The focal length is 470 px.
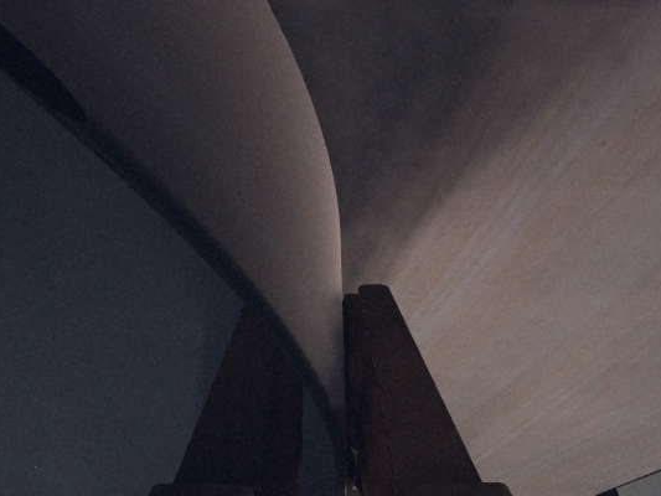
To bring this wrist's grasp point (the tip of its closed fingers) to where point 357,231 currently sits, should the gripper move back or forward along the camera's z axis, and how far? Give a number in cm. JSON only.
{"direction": "forward", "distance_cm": 1.8}

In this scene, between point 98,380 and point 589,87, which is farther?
point 98,380

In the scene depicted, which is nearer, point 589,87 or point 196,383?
point 589,87

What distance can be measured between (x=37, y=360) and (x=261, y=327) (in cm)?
5.5

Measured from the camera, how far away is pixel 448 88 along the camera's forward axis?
6.6 centimetres

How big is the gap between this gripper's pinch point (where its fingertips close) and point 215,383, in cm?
2.4

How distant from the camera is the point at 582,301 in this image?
0.106 m

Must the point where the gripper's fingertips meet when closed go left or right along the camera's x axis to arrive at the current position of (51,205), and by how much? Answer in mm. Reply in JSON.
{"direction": "left", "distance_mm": 33}

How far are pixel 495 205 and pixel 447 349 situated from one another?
1.96 inches

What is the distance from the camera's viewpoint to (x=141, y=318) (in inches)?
2.93

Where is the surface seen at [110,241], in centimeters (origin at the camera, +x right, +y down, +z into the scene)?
(-2.9, -0.1, 6.1)

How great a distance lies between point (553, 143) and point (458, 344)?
60mm

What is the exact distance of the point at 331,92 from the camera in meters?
0.066

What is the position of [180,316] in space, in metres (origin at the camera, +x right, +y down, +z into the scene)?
(-0.024, 0.011, 0.074)

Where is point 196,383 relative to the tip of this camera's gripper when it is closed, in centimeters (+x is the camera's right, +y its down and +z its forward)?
(-2.5, 1.5, 2.3)

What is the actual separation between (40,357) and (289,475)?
0.068 metres

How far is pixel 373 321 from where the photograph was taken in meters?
0.058

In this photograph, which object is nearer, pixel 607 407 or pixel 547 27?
pixel 547 27

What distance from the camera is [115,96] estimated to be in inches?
0.67

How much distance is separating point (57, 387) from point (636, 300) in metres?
0.125

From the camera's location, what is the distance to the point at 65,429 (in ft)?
0.358

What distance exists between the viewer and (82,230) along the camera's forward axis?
5.9 cm

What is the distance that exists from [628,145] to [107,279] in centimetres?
8.2

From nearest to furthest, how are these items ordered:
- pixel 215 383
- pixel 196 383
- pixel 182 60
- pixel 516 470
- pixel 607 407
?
pixel 182 60 → pixel 215 383 → pixel 196 383 → pixel 607 407 → pixel 516 470

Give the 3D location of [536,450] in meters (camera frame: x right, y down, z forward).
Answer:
(0.077, 0.076, 0.179)

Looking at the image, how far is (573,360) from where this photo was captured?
126 millimetres

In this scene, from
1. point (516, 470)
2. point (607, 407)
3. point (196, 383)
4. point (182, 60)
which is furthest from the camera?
point (516, 470)
